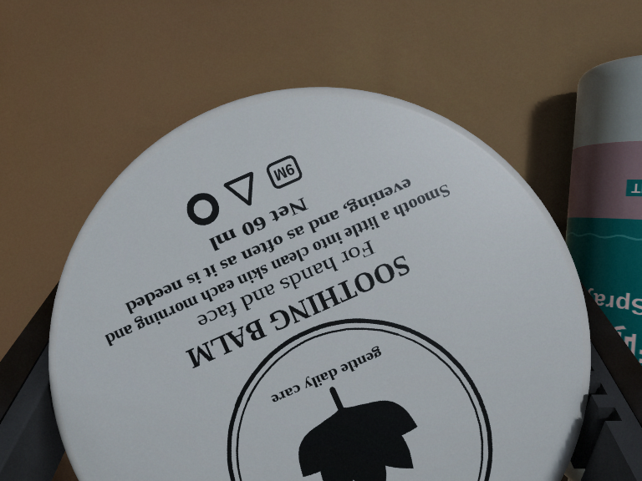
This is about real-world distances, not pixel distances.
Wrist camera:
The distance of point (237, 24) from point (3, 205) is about 8.1cm.
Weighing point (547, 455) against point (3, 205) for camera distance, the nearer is point (547, 455).
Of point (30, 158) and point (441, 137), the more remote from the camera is point (30, 158).
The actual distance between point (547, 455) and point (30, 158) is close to 14.4cm.
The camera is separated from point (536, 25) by 15.1cm.
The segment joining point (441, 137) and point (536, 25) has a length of 10.2cm.
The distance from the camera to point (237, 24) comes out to 15.1cm.
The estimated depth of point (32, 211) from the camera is 15.3cm.
